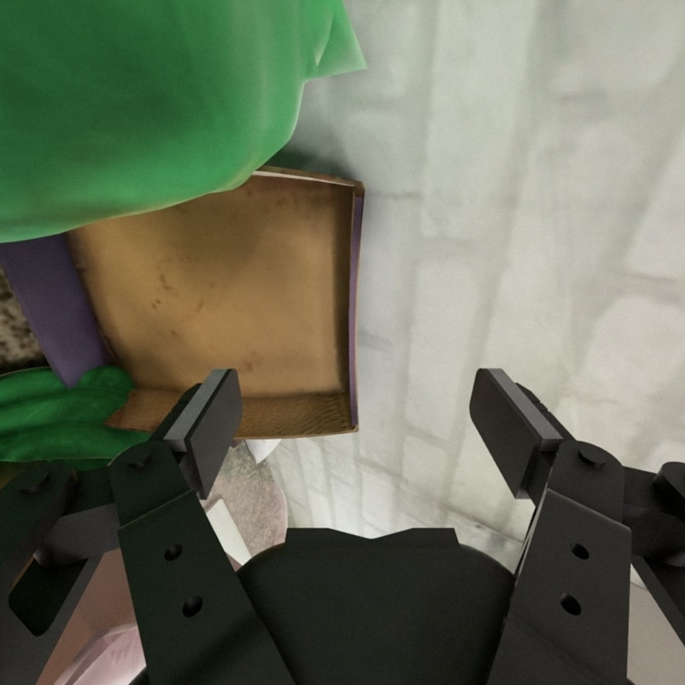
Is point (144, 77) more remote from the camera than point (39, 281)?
no

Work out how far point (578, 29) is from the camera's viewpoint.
about 139 millimeters

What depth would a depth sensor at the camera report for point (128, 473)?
about 67 millimeters

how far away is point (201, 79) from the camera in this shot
about 72 millimeters

